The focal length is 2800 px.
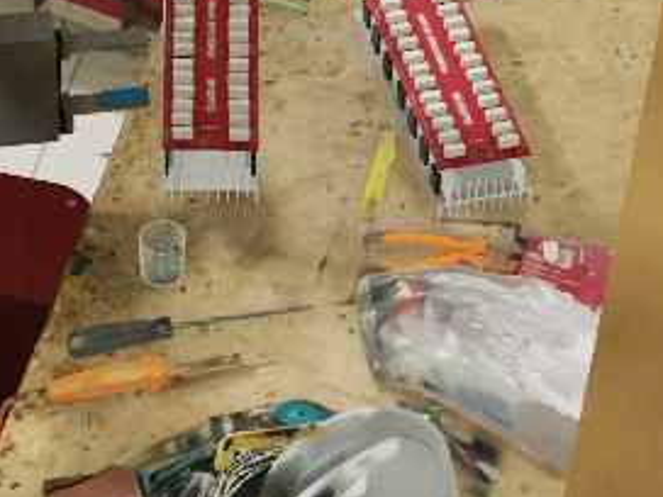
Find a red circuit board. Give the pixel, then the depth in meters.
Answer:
[223, 52], 2.916 meters

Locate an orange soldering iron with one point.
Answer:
[120,381]

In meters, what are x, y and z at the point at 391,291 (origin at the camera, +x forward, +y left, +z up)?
(2.743, -0.058, -0.042)

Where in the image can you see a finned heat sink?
[437, 118]

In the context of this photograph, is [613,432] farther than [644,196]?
No

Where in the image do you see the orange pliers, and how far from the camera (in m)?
(459,257), 2.801 m

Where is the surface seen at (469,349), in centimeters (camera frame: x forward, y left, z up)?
(265.3, -13.0, -9.6)

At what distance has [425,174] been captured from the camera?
287.6 centimetres

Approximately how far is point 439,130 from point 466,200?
0.253 ft

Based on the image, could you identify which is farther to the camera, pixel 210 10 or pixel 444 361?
pixel 210 10

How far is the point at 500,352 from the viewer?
2653mm

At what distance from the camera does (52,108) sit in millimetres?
2840

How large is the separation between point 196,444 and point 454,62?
1.784ft

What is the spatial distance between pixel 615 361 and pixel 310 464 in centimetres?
67.5

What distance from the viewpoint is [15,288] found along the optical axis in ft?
10.90

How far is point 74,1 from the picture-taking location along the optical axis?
4104 millimetres

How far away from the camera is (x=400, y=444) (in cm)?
251.9

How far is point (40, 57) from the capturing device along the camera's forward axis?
2786mm

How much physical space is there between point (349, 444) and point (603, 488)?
725mm

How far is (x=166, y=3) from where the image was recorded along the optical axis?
116.69 inches
